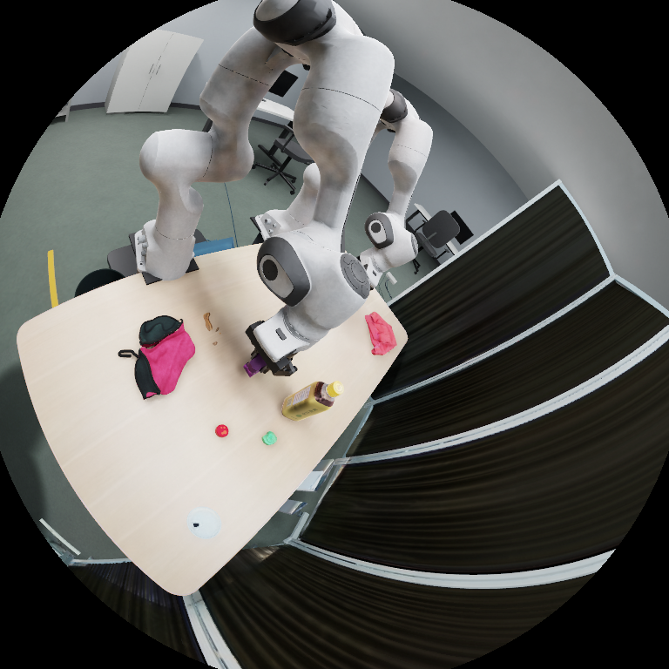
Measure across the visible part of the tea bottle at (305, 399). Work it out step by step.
True span ≈ 6.7 cm
Edge pixels: (300, 389), (313, 415)
Span in the image = sqrt((313 - 300)^2 + (415 - 389)^2) = 29 px
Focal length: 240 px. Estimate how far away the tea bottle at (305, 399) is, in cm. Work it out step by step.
Distance = focal length * true span / span in the image = 240 * 6.7 / 29 = 55.4 cm
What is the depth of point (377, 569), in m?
0.481
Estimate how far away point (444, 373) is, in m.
1.220
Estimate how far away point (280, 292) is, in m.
0.348
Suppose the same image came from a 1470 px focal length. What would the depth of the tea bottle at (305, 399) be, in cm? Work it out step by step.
Distance = focal length * true span / span in the image = 1470 * 6.7 / 29 = 339.6 cm
